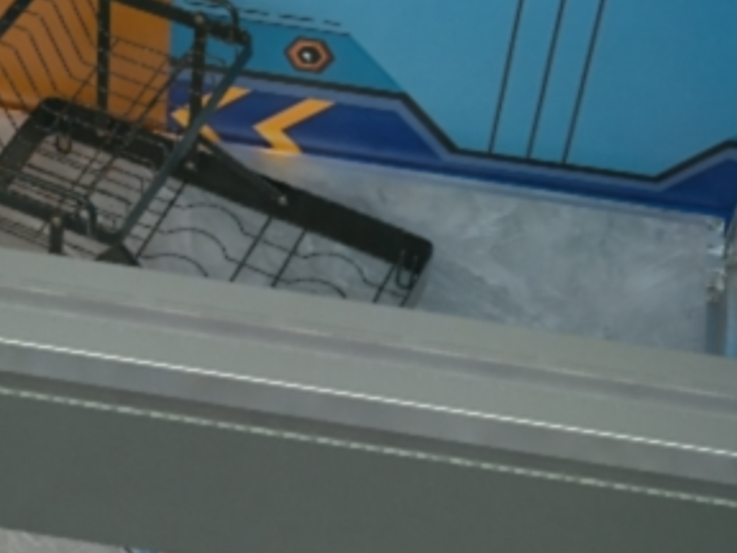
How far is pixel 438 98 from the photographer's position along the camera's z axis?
200.2 cm

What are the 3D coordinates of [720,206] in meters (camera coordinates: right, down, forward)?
(0.347, -0.069, 2.073)

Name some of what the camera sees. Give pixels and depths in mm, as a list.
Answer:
- black dish rack (249, 195): 1948 mm

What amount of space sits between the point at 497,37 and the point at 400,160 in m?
0.191

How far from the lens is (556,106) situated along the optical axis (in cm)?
199.4

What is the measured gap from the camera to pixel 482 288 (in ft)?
6.407

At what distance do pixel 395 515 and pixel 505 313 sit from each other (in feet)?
4.126

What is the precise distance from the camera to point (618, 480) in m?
0.660

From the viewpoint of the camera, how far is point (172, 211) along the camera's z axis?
1.977 metres

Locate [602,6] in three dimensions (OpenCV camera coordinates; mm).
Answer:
(211, -244, 1896)

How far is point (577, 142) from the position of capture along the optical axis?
6.648ft

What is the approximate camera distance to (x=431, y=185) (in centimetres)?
203.9

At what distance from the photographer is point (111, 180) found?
1.958 metres
